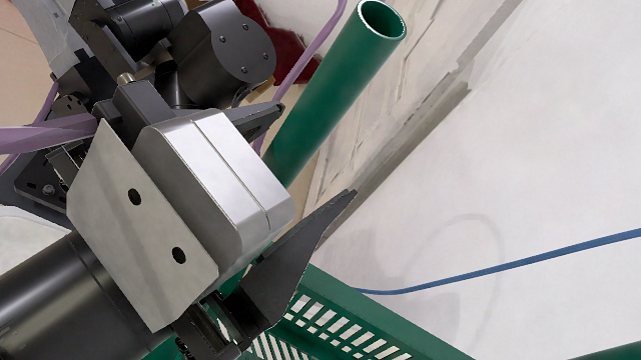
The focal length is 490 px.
1. How far off is the green pole at [344, 69] from the green plastic rack at [351, 301]? In inches, please.
7.5
2. Would you say the green pole at [344, 69] lies more than 2.9 in from where the camera is?
yes
3. For the log: distance between the spot at pixel [104, 196] and the spot at pixel [123, 102]? In inches, please.
1.1
4. Now find how far the spot at pixel [272, 290] is from the spot at pixel [96, 51]. In inches, please.
12.5
5. depth from camera for the green plastic rack at [351, 301]
In inches, please.
12.8
6. Estimate how far from the lens the spot at pixel [123, 102] is. In inches, please.
5.3
